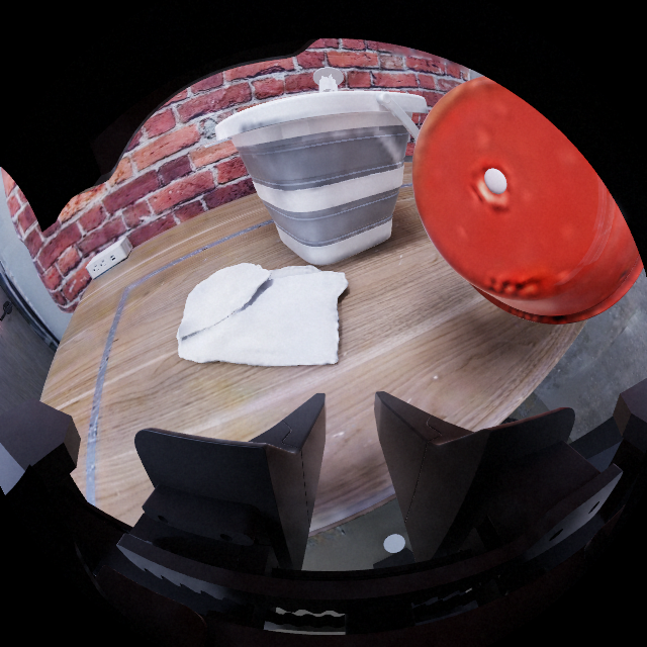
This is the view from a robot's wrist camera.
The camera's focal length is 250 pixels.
Of point (90, 477) and the white power outlet box near (99, 263), the one farther from the camera is the white power outlet box near (99, 263).
Of point (272, 309) and point (552, 259), the one farther from the camera is point (272, 309).
Of point (343, 383) and the white cloth near (239, 308), the one farther from the camera is the white cloth near (239, 308).
Of point (238, 311) and point (462, 87), the one farther from the camera is point (238, 311).
From the lens, point (164, 326) is about 28.6 cm away.
